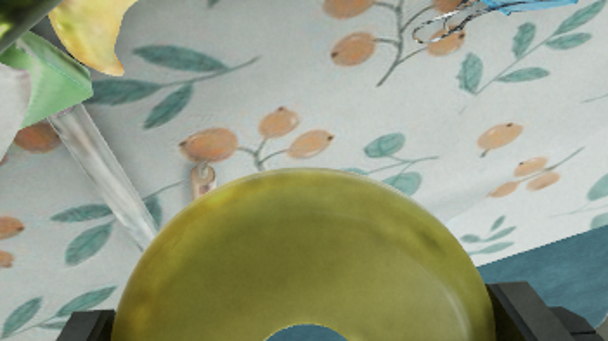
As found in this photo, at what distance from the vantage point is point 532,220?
57.2 cm

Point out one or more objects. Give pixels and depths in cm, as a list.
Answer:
- clear plastic tube (122, 187): 38.5 cm
- yellow green disc (206, 276): 13.7 cm

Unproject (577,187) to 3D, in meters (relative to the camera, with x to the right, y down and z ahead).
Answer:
(0.170, 0.011, 0.546)

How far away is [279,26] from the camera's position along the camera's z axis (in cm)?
33.8

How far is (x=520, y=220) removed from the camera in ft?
1.860

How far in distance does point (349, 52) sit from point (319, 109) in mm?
40

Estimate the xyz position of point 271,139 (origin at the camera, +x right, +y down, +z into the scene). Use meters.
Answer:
(-0.015, -0.015, 0.406)

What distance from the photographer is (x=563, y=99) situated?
446 millimetres

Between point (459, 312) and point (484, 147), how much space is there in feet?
1.110

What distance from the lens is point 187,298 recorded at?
5.40 inches

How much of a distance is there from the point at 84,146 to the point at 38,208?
0.072 meters

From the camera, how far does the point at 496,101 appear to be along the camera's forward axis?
0.430 m

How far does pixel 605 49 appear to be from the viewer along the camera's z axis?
1.364 ft

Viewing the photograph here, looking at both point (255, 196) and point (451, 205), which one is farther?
point (451, 205)

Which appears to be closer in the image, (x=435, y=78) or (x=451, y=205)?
(x=435, y=78)

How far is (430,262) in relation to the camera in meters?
0.138

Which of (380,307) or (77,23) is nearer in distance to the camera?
(380,307)

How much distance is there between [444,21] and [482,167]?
144 millimetres
